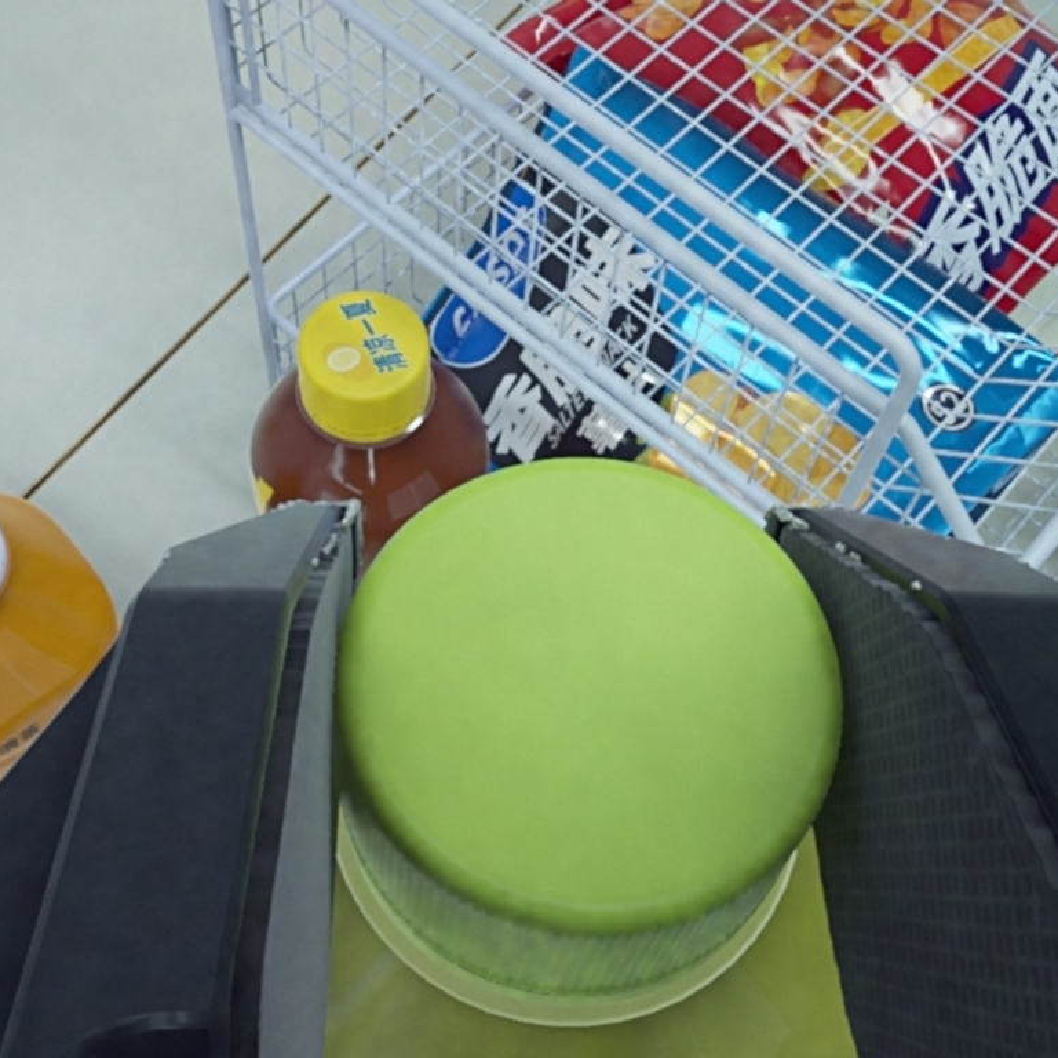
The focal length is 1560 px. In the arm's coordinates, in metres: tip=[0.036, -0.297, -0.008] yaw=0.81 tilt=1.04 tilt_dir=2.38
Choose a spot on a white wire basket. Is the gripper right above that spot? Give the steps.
White wire basket: pixel (229, 79)
Spot straight below the gripper: (548, 600)
Gap right in the image ≈ -0.056 m
Gap up in the image ≈ 0.211 m
Image right, in the arm's axes = (cos(yaw), sin(yaw)) = (cos(0.81), sin(0.81)) = (0.689, 0.724)
Image up, in the arm's axes = (-sin(yaw), cos(yaw)) = (-0.724, 0.689)
Move = gap right × image right + gap up × image up = -0.056 × (0.689, 0.724) + 0.211 × (-0.724, 0.689) = (-0.191, 0.105) m
New position = tip + move = (0.036, -0.297) + (-0.191, 0.105) = (-0.155, -0.192) m
Length of the move = √((-0.191)² + 0.105²) = 0.218 m
Lined up (within 0.02 m)? 0.218 ≥ 0.02, so no
